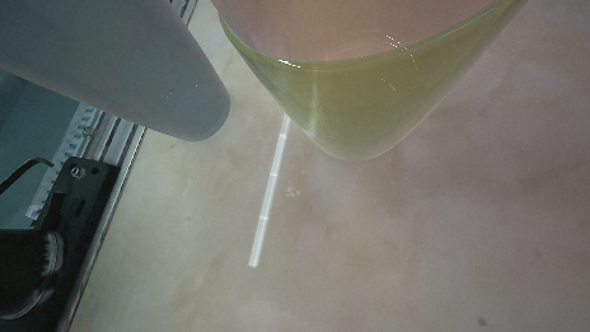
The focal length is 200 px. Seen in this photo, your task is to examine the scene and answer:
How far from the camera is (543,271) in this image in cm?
9.0

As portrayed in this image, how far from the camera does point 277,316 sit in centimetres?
11.2

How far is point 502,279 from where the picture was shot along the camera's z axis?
9.3cm

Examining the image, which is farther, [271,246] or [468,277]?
[271,246]

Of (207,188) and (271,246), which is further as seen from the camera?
(207,188)

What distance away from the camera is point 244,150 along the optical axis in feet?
0.504

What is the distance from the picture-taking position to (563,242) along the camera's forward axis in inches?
3.62

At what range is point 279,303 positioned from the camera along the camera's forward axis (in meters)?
0.114

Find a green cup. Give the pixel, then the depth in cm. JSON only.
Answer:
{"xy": [355, 129], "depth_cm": 6.9}

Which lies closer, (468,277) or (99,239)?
(468,277)

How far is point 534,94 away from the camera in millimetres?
113

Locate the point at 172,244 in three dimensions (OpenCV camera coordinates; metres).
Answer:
(-0.093, 0.059, 0.146)

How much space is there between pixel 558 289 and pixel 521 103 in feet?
0.293

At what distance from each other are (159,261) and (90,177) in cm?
11.3

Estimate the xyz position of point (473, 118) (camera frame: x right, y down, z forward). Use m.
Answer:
(0.099, -0.026, 0.117)

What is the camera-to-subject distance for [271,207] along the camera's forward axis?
0.438ft

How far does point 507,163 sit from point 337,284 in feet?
0.352

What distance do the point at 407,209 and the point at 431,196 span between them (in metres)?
0.014
